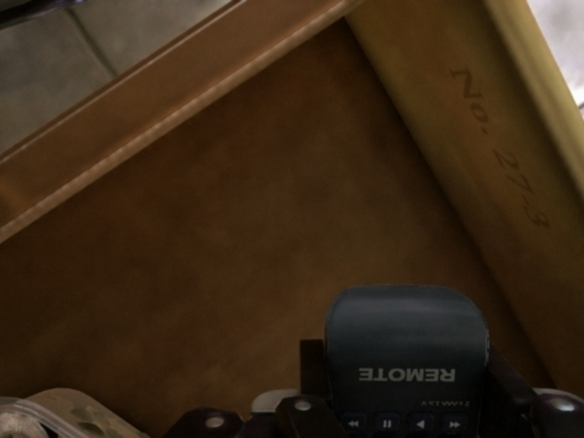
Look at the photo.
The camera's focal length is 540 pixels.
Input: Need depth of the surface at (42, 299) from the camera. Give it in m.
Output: 0.261
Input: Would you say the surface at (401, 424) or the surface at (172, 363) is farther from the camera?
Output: surface at (172, 363)
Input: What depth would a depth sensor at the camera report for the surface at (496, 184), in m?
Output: 0.207
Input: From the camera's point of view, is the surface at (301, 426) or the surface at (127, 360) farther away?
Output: surface at (127, 360)
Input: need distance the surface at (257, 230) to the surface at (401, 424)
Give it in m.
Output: 0.139
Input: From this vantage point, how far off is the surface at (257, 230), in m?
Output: 0.268
